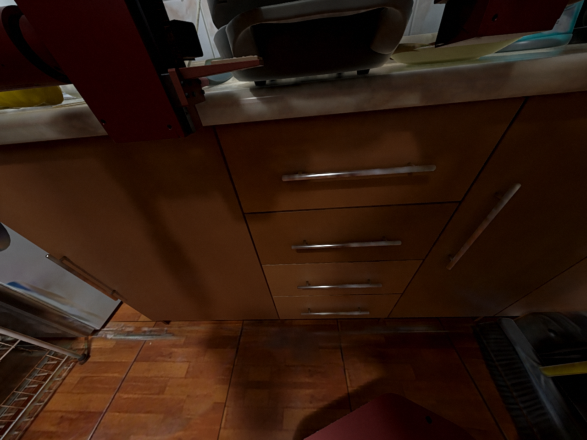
- Which would the camera see as farther away: the wire rack at x=16, y=385 or the cabinet door at x=563, y=293?
- the wire rack
- Which would the camera see as farther away: the spot at x=290, y=284 or the drawer at x=289, y=239?
- the spot at x=290, y=284
- Which would the camera see as farther away: the spot at x=41, y=141 or the spot at x=11, y=262?
- the spot at x=11, y=262
- Which would the camera see as farther away: the spot at x=504, y=411 or the spot at x=246, y=133?
- the spot at x=504, y=411
